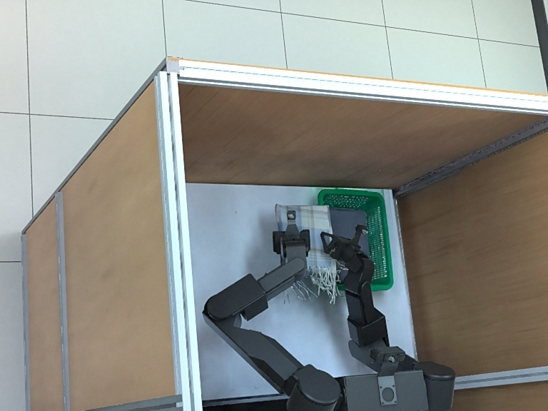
range to the green plastic basket at <376, 286>: 9.5 ft
range to pixel <242, 244>: 9.3 ft
range to pixel <158, 17>: 12.4 ft
range to pixel <252, 375>: 9.0 ft
